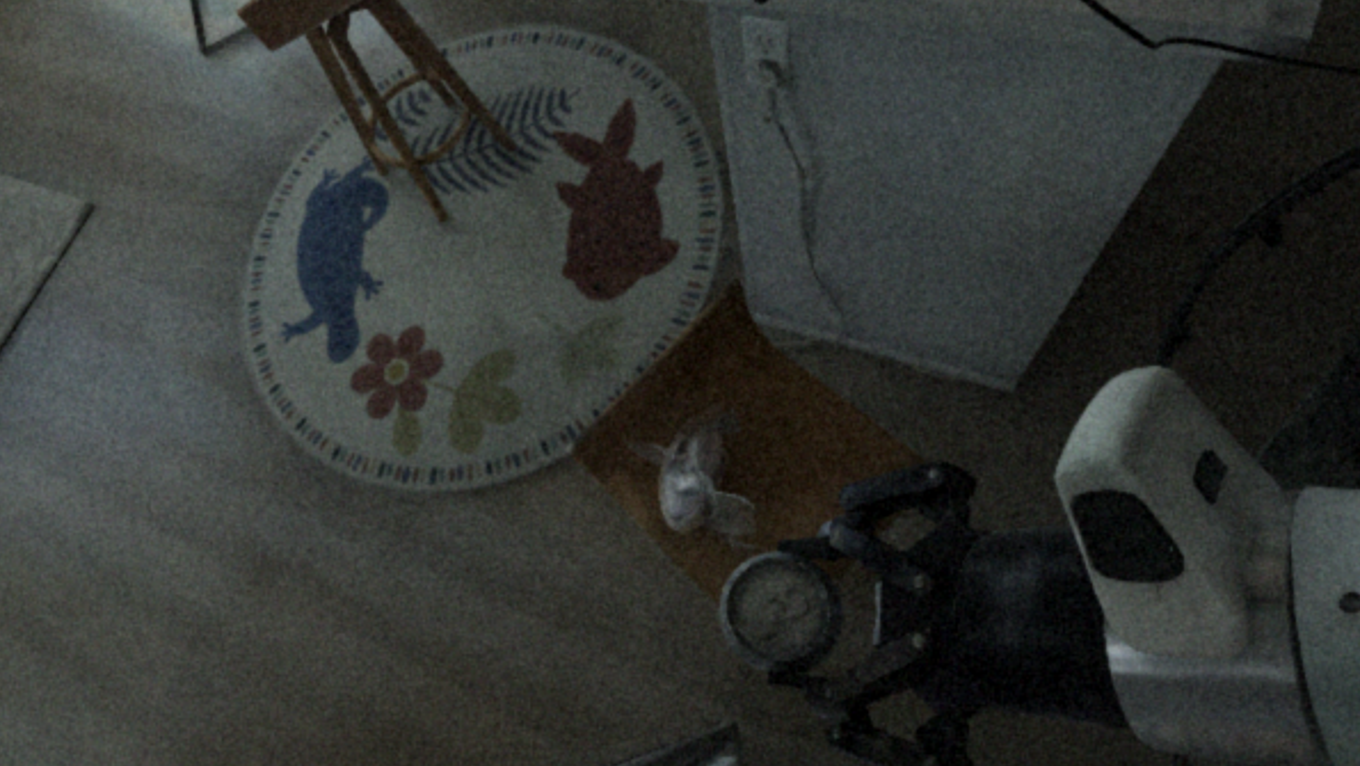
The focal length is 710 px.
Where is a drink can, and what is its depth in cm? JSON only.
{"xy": [762, 623], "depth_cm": 37.3}
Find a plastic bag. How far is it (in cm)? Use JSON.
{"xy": [682, 479], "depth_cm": 84.9}
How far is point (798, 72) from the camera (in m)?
1.029
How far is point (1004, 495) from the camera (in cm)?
151.5
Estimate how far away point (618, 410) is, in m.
1.008
